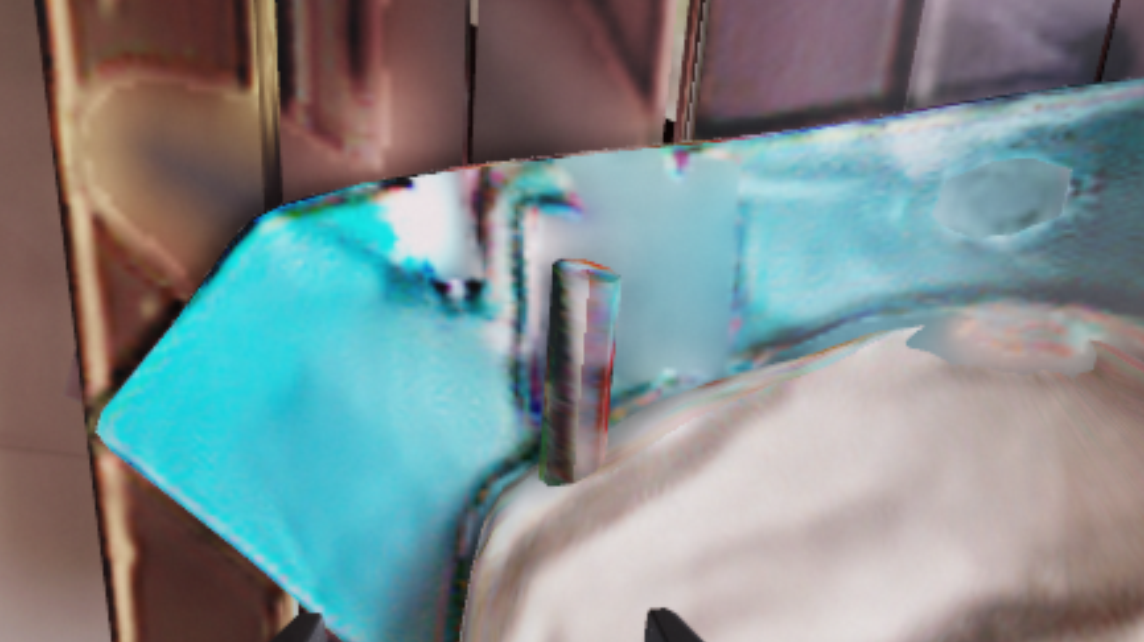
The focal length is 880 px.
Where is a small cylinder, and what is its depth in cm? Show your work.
Pixel: (582, 342)
Edge pixels: (572, 483), (587, 261)
Size in the image = sqrt((587 - 572)^2 + (483 - 261)^2) = 223 px
Physical size ≈ 6.0 cm
Distance from the camera = focal length * physical size / size in the image = 880 * 6.0 / 223 = 23.7 cm
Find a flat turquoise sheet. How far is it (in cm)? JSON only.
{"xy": [302, 331], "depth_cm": 24.3}
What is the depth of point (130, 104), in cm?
24.0
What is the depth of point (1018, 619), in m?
0.215
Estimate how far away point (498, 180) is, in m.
0.224
